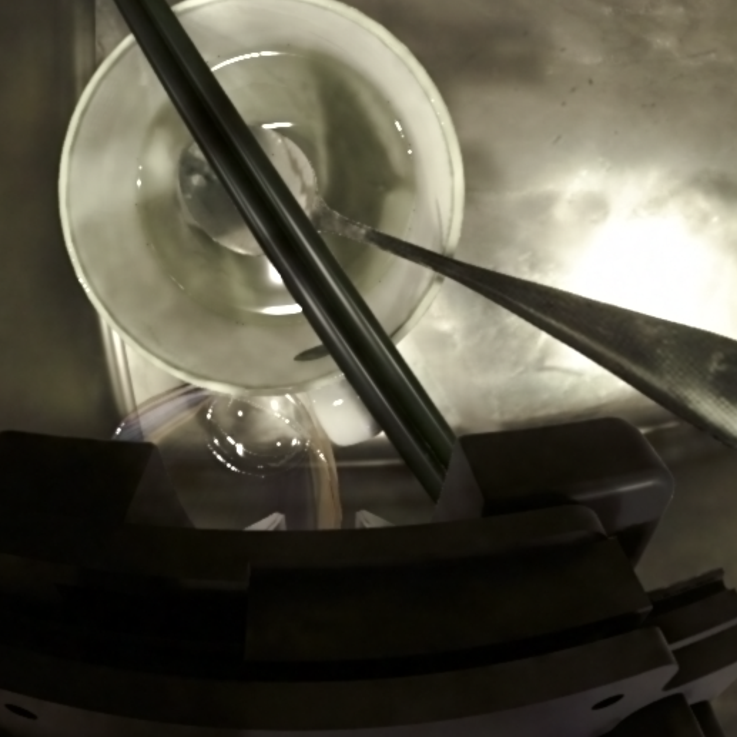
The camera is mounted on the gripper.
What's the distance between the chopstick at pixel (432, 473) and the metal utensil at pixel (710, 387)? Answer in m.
I'd say 0.077 meters.
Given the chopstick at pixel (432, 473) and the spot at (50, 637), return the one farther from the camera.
That's the chopstick at pixel (432, 473).
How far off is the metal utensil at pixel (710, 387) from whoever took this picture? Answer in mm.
About 101 millimeters from the camera.
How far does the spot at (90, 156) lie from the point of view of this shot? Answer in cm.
Depth: 13.5 centimeters.
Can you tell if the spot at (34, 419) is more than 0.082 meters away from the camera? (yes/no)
yes
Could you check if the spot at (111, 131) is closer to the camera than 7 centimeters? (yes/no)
no
